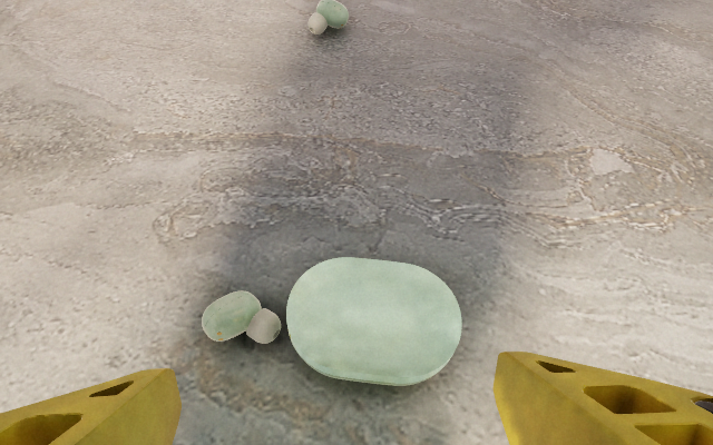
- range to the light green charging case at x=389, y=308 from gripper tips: 4.0 cm
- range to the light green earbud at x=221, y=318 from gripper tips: 6.2 cm
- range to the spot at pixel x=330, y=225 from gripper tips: 9.3 cm
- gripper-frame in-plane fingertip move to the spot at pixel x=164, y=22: 11.3 cm to the left, then 9.3 cm up
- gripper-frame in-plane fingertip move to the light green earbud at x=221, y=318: 4.1 cm to the left, then 1.4 cm down
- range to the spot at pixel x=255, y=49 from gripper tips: 22.4 cm
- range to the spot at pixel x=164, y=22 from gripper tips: 27.3 cm
